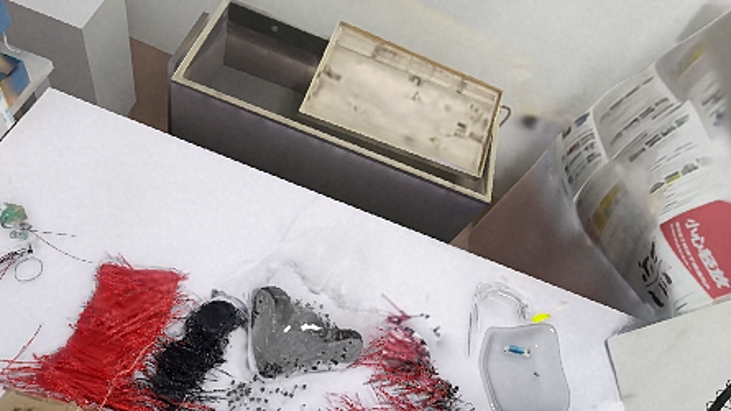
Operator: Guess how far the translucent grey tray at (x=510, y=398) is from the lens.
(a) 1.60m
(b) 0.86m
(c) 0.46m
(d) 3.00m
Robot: (b)
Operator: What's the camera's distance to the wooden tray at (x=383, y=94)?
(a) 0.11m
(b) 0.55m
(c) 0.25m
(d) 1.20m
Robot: (d)
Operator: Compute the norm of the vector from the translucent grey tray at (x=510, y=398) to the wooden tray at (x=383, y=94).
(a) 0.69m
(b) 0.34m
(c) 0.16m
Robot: (a)
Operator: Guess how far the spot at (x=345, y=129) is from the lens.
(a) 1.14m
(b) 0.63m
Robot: (a)
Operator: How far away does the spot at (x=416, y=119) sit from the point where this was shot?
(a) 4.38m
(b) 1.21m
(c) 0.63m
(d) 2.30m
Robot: (b)
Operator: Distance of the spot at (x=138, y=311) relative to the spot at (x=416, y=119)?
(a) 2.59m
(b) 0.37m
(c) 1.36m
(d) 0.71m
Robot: (d)
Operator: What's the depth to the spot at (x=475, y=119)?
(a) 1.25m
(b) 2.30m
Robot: (a)
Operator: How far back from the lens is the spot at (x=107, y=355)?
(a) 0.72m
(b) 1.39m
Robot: (a)
